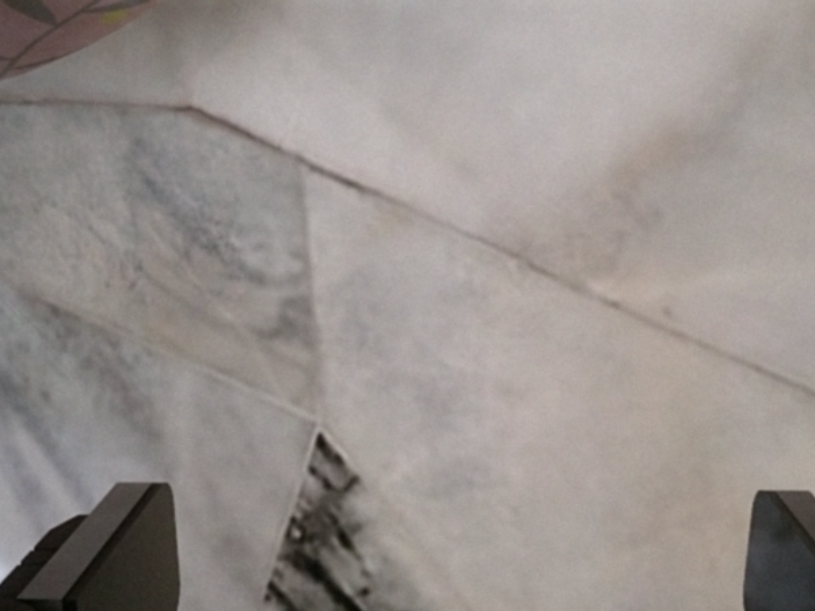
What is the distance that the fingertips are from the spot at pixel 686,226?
381 mm

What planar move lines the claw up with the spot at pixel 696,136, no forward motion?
right by 117 mm and up by 43 mm

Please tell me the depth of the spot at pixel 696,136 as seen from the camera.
483 mm

